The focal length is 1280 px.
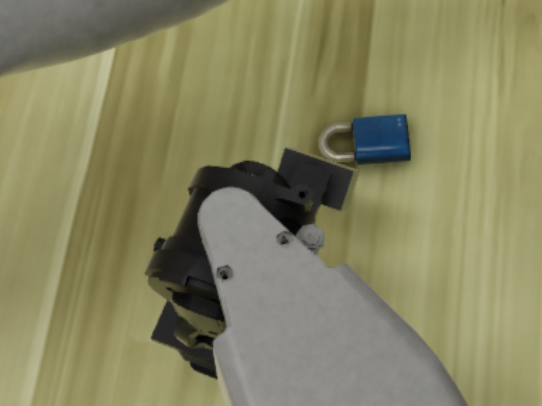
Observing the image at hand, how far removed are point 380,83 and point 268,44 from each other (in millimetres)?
86

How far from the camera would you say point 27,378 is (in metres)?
0.811

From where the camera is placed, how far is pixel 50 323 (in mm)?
827

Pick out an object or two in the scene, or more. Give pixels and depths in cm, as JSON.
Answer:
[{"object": "blue padlock", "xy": [391, 133], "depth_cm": 85.7}]

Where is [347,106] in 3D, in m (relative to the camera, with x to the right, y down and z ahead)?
(0.053, -0.067, 0.885)

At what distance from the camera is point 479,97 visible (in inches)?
34.67

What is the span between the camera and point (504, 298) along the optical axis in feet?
2.668

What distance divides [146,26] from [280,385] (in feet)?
0.571

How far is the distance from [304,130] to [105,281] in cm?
17.1

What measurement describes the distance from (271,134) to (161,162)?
78 mm

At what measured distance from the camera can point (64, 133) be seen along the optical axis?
891 mm

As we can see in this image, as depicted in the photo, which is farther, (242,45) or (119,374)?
(242,45)

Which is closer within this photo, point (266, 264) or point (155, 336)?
point (266, 264)

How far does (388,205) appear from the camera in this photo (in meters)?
0.848

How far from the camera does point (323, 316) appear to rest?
54.1cm

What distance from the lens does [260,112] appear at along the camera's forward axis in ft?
2.913

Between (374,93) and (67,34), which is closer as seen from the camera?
(67,34)

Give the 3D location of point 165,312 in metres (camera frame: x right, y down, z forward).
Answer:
(-0.059, 0.061, 0.715)
